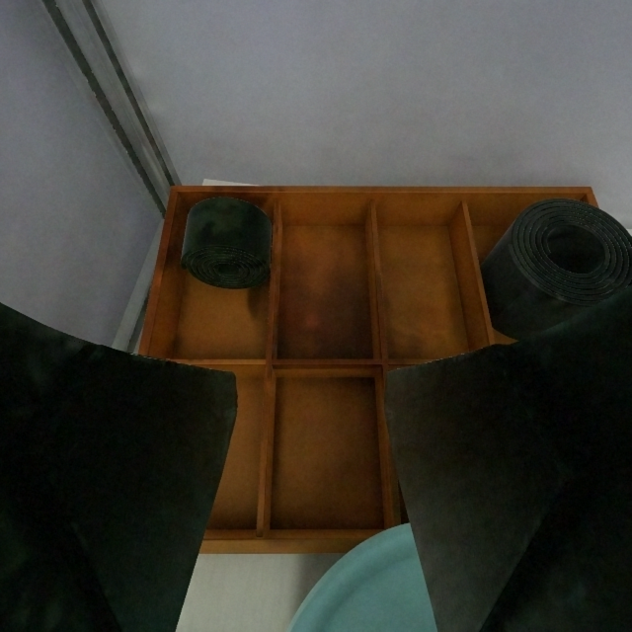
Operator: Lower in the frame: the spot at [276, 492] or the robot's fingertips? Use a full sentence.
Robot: In the frame, the spot at [276, 492] appears lower than the robot's fingertips.
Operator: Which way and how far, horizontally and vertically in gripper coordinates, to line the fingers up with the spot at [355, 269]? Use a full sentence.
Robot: It's 1.4 in right and 2.8 in down in the gripper's frame.
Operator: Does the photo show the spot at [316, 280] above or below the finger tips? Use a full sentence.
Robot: In the photo, the spot at [316, 280] is above the finger tips.
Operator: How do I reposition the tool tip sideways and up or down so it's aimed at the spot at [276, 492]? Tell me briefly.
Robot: Correction is 1.0 in left and 6.7 in down.
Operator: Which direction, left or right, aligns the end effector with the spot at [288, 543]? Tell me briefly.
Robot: The spot at [288, 543]? left.
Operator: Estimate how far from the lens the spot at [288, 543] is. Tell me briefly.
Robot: Maybe 8.0 in.
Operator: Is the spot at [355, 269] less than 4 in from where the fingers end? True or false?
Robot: false
